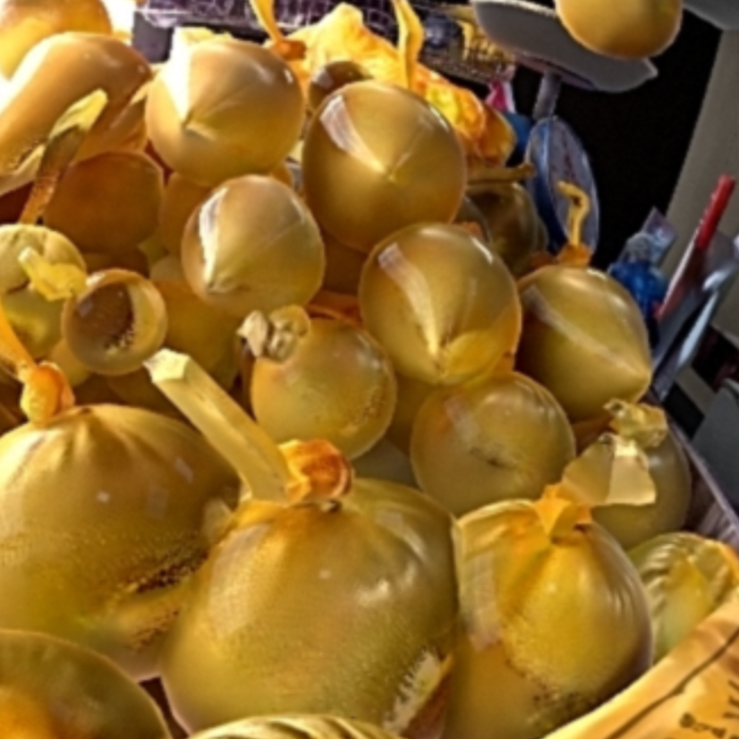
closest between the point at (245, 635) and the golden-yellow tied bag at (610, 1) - the point at (245, 635)
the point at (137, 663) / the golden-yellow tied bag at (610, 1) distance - 59.2 centimeters
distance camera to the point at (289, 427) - 34.4 centimeters
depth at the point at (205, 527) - 21.8 centimeters
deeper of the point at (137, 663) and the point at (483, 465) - the point at (483, 465)
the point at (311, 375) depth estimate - 33.8 centimeters
